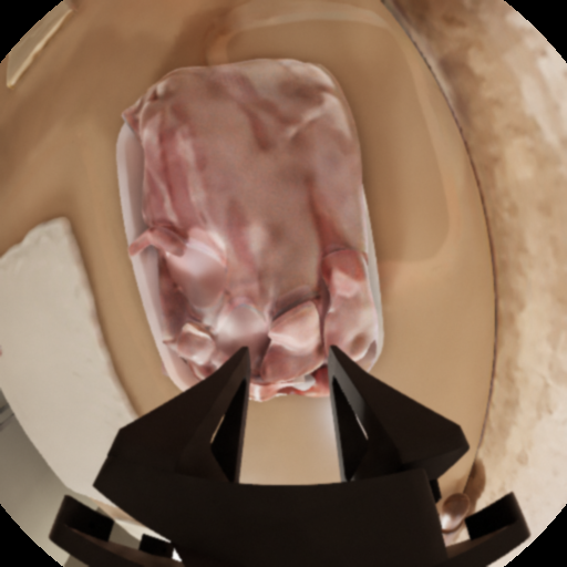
[INFO] distance camera to the white tray at (181, 377): 14.5 centimeters.
[INFO] the surface at (228, 251) camera range: 11.0 centimeters.
[INFO] farther object (the surface at (6, 280) | the surface at (166, 232)): The surface at (6, 280).
[INFO] measured depth of the surface at (274, 372): 12.7 centimeters.
[INFO] the surface at (274, 372) ↔ the surface at (202, 158) distance: 11.2 centimeters.
[INFO] distance to the surface at (30, 361) minus distance to the surface at (224, 202): 5.9 centimeters.
[INFO] the surface at (202, 158) range from camera: 9.5 centimeters.
[INFO] dist the surface at (6, 280) to the white tray at (181, 377): 23.7 centimeters.
